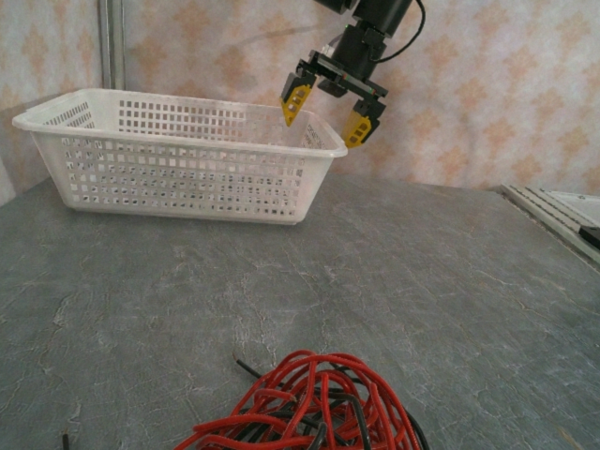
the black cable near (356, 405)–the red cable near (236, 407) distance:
0.083 metres.
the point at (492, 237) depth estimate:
0.588 metres.
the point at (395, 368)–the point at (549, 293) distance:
0.240 metres.
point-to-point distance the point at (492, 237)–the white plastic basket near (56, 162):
0.534 metres.
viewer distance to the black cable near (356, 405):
0.195 metres.
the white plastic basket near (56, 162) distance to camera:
0.445 metres.
